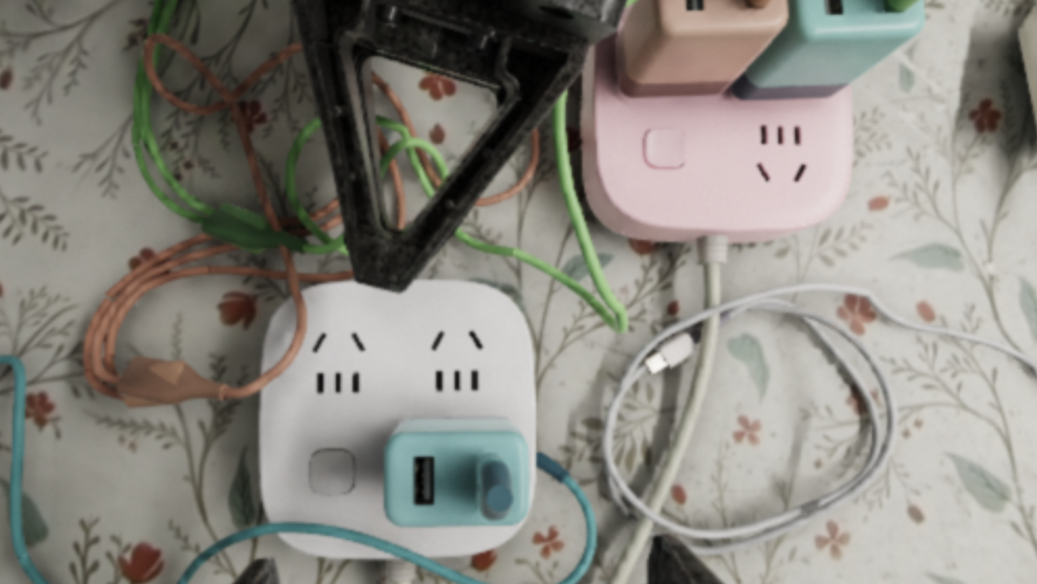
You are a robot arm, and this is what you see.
What gripper opening do I need for the teal plug at (x=493, y=480)?
Around 4 centimetres

